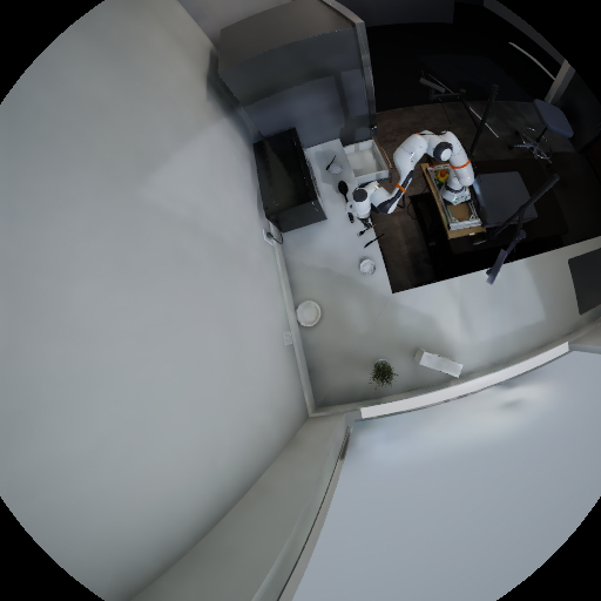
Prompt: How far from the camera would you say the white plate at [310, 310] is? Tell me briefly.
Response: About 1.50 metres from the camera.

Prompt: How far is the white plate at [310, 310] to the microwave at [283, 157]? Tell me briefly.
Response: About 0.95 metres apart.

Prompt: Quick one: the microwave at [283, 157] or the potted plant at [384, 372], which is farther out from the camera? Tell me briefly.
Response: The microwave, by depth.

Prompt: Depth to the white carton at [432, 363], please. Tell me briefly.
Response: The camera is 1.10 metres from the white carton at [432, 363].

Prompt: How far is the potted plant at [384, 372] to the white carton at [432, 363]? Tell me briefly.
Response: They're about 0.26 metres apart.

